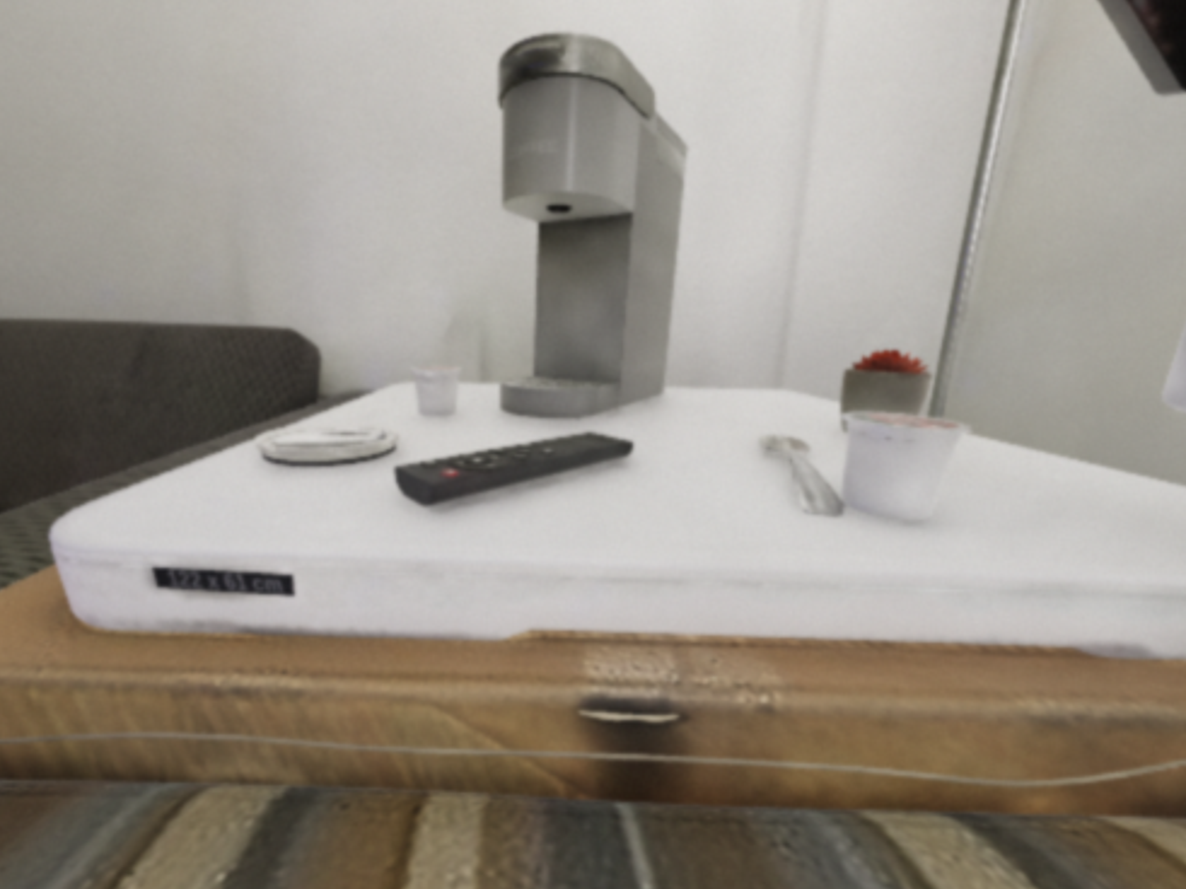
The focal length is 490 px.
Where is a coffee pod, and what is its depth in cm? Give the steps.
Pixel: (899, 479)
Edge pixels: (905, 415), (905, 519)
Apparent span = 519 - 415 = 104 px
Real span ≈ 4.8 cm
Distance from the camera = focal length × real span / apparent span = 490 × 4.8 / 104 = 22.6 cm
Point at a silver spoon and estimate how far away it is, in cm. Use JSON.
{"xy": [803, 472], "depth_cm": 27.4}
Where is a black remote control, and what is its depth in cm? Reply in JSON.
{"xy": [438, 474], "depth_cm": 23.7}
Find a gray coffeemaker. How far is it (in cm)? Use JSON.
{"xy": [578, 177], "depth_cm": 40.5}
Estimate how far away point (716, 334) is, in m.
0.921
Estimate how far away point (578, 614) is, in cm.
19.1
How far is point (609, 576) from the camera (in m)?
0.185
